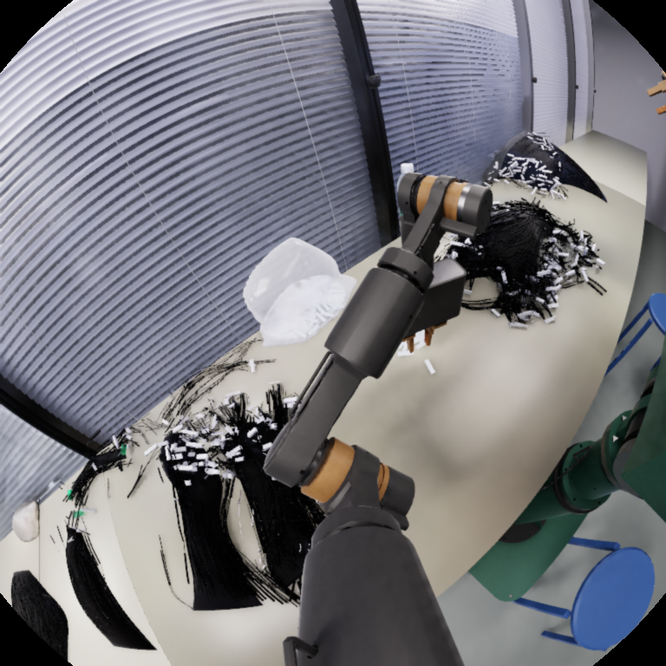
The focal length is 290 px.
Distance of pixel column 184, row 394 from the lens? Use cm. -> 60.6cm
Along the viewing direction, how far away is the stool near column 581, row 543? Use cm. -> 49.8cm
distance pixel column 286, row 381 and the stool near column 581, row 543
Use cm. -> 104.5cm
How far off is pixel column 493, row 225 from whoever took this picture? Use cm. -> 64.3cm
